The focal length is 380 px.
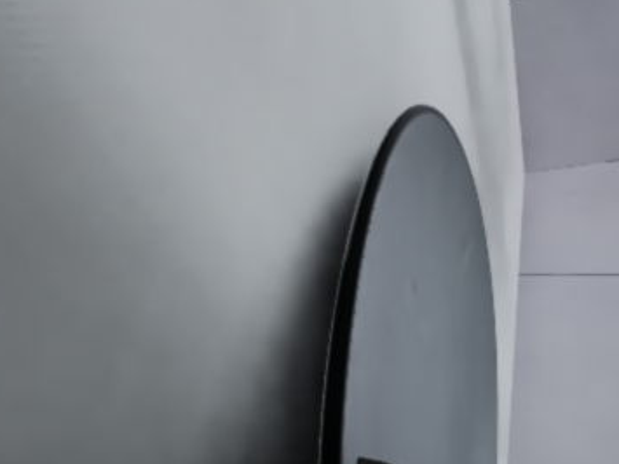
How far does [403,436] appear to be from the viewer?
133 millimetres

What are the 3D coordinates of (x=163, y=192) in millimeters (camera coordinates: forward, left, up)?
(69, 24, 6)

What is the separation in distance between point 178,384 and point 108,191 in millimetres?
34

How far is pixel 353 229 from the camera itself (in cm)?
7.5

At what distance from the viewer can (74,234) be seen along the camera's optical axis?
56 mm

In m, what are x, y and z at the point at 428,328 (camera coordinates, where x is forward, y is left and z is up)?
(0.169, -0.055, -0.046)

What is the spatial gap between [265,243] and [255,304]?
14 millimetres

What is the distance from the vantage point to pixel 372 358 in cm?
11.2

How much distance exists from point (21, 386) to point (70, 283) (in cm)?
1.4

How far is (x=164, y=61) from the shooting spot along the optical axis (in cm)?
7.2

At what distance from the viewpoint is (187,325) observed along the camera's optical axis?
0.07m

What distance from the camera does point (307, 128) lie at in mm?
108

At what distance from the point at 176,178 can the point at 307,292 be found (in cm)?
4.6

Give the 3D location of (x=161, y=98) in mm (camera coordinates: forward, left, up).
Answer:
(70, 25, 22)

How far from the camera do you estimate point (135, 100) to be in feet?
0.22

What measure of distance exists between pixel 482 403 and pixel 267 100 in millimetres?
221

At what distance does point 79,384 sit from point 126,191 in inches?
1.14

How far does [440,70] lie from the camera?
24.1 centimetres
